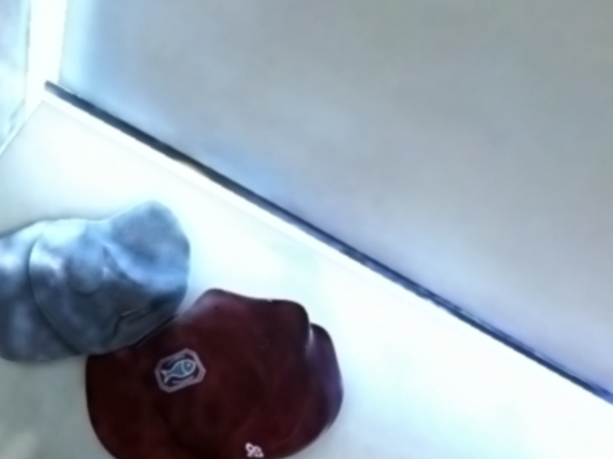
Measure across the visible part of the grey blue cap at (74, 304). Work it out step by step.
Real size ≈ 15.0 cm
Opposite edges: (57, 221), (84, 353)
Apparent size = √((84 - 57)² + (353 - 221)²) = 135 px
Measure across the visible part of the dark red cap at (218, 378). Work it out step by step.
Real size ≈ 26.9 cm
Opposite edges: (87, 404), (337, 356)
Apparent size = √((337 - 87)² + (404 - 356)²) = 255 px
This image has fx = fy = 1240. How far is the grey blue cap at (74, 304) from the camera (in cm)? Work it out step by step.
Distance = focal length × real size / apparent size = 1240 × 15.0 / 135 = 137.8 cm
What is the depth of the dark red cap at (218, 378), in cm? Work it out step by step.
Distance = focal length × real size / apparent size = 1240 × 26.9 / 255 = 130.8 cm
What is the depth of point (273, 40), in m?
1.202
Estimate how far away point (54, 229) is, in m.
1.360
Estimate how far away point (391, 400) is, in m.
1.396
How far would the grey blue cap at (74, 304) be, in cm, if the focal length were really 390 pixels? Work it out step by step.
Distance = focal length × real size / apparent size = 390 × 15.0 / 135 = 43.3 cm
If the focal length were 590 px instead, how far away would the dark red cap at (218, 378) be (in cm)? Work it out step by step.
Distance = focal length × real size / apparent size = 590 × 26.9 / 255 = 62.2 cm
